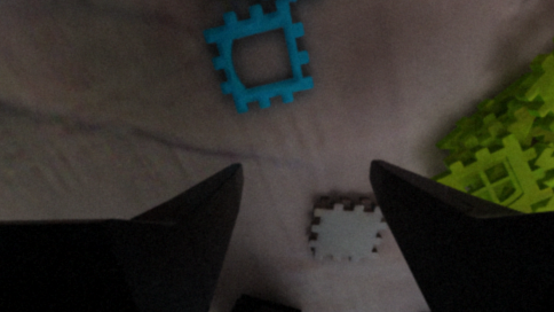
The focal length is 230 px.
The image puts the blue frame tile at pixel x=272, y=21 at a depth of 121mm.
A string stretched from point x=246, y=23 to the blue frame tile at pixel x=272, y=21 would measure 14mm.
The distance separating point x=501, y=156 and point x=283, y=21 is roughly 141mm.
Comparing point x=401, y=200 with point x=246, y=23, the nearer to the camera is point x=401, y=200.
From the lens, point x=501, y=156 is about 125mm away.
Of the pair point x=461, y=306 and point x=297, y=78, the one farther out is point x=297, y=78.
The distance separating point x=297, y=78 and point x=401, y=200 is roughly 85mm.
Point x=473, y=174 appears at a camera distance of 132mm.
